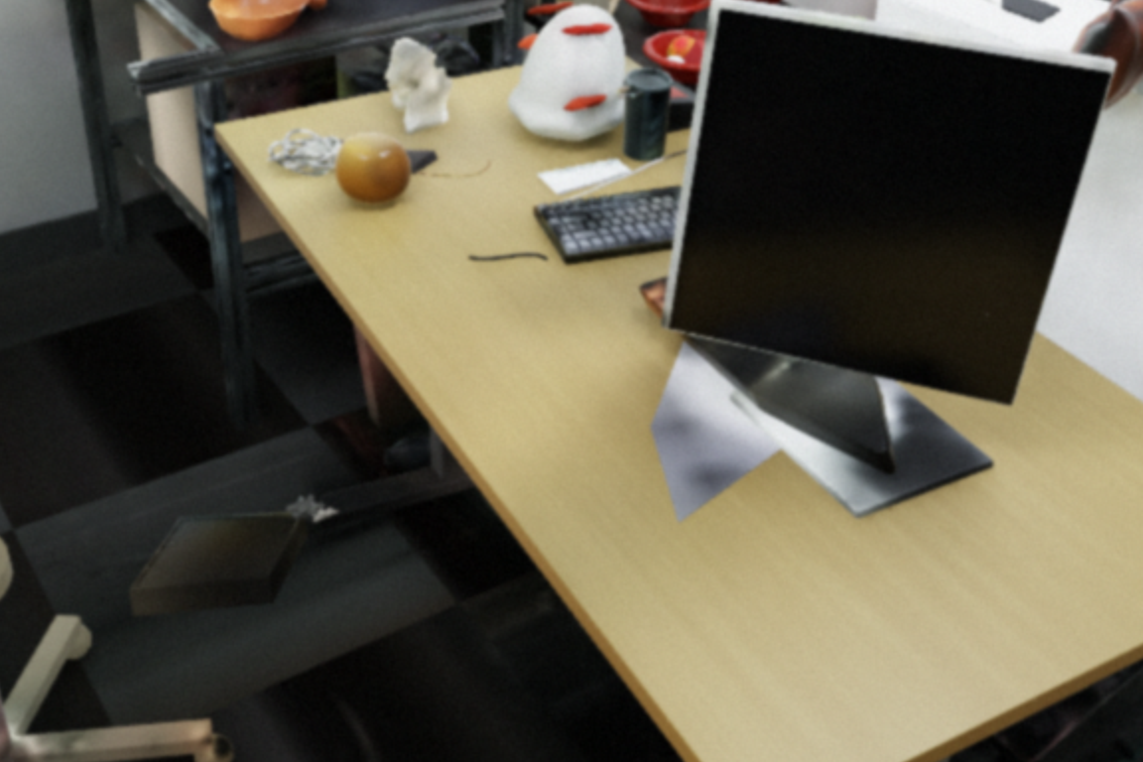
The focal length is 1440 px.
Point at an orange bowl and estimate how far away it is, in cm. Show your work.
Location: (272, 12)
Edge pixels: (212, 10), (301, 10)
Apparent size = 301 − 212 = 89 px
True size ≈ 16.4 cm
Depth = focal length × true size / apparent size = 1440 × 16.4 / 89 = 265.3 cm
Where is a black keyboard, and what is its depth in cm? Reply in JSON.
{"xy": [574, 235], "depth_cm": 203.8}
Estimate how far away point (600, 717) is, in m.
2.29
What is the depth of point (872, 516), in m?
1.58
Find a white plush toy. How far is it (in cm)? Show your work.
Location: (564, 94)
Edge pixels: (560, 138), (582, 6)
Apparent size = √((582 − 560)² + (138 − 6)²) = 134 px
True size ≈ 21.1 cm
Depth = focal length × true size / apparent size = 1440 × 21.1 / 134 = 226.7 cm
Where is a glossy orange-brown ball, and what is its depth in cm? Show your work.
Location: (362, 177)
Edge pixels: (335, 168), (410, 168)
Apparent size = 410 − 335 = 75 px
True size ≈ 10.9 cm
Depth = focal length × true size / apparent size = 1440 × 10.9 / 75 = 209.3 cm
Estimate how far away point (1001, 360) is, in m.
1.60
